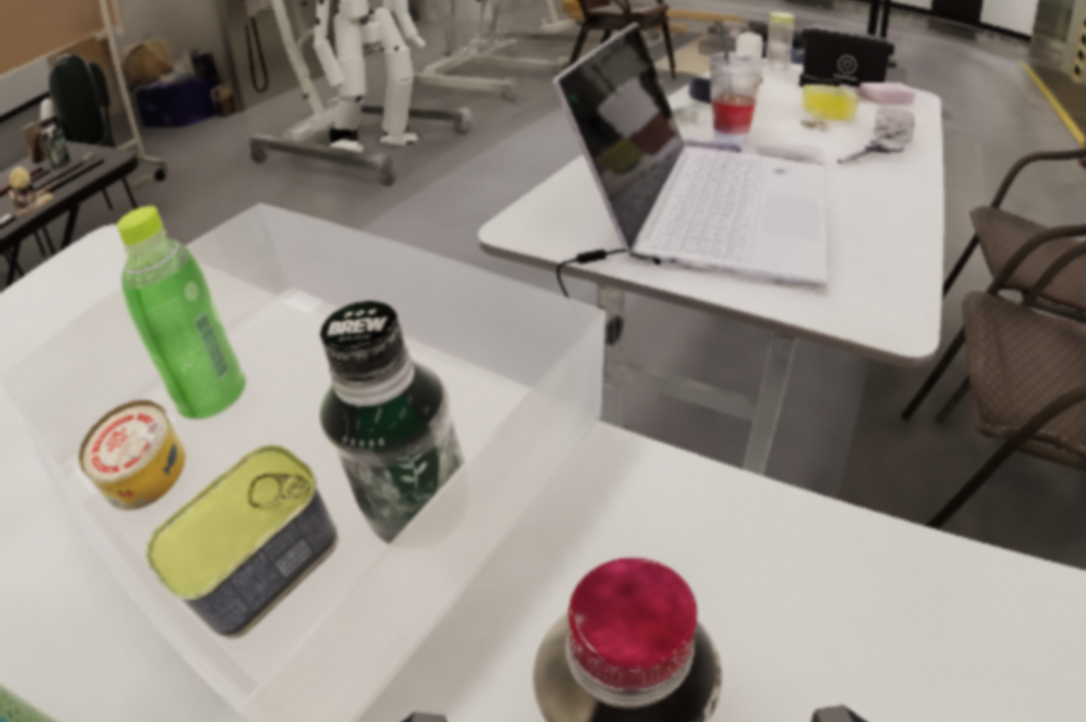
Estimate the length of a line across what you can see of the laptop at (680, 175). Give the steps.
Physical span ≈ 39.0 cm
Opposite edges: (553, 78), (826, 287)
Span in the image = √((826 − 553)² + (287 − 78)²) = 344 px
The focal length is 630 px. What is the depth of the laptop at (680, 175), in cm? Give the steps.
Depth = focal length × physical span ÷ span in the image = 630 × 39.0 ÷ 344 = 71.4 cm
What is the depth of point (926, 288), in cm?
70.7
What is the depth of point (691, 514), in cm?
34.0
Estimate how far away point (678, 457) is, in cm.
37.5
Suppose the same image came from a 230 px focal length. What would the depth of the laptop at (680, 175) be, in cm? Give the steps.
Depth = focal length × physical span ÷ span in the image = 230 × 39.0 ÷ 344 = 26.1 cm
